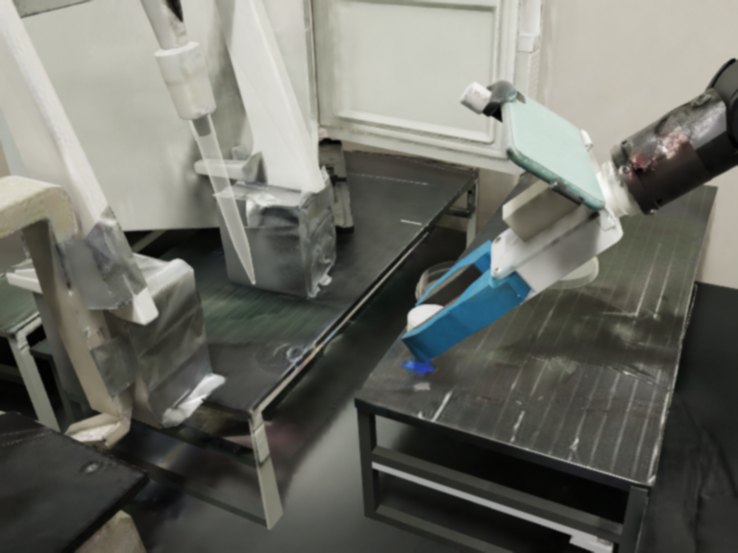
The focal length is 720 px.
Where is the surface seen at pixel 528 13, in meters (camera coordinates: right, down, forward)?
(0.195, -0.322, 0.882)

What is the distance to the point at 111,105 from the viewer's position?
0.77 meters

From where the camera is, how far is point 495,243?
1.971 feet

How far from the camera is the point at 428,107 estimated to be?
995 mm

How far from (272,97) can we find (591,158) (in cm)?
32.3

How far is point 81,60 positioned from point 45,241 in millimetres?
324

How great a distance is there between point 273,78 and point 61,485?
1.345ft

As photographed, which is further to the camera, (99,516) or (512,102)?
(512,102)

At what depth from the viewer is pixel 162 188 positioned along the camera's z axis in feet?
2.70

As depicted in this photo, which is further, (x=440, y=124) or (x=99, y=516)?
(x=440, y=124)

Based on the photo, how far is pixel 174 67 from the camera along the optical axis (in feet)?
1.86

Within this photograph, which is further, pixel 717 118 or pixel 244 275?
pixel 244 275

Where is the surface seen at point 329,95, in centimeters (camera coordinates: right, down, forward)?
(-6.0, -27.2, 108.0)

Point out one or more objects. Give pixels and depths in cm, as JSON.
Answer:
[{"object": "white pipette", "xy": [190, 65], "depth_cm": 57.0}]

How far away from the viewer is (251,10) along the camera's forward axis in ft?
2.21

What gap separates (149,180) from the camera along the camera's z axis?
2.680 ft

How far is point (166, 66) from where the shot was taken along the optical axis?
56.9 centimetres

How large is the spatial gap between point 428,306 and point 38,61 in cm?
35.4
